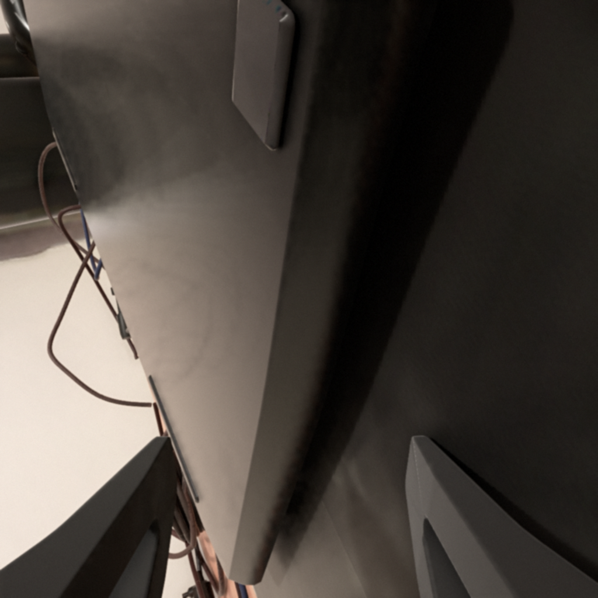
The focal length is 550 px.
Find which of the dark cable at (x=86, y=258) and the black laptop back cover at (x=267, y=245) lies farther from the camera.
dark cable
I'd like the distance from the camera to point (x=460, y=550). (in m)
0.077
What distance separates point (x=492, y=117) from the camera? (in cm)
7.4
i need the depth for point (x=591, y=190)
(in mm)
63
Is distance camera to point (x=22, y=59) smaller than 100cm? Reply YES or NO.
YES
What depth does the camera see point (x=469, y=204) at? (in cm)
8.2
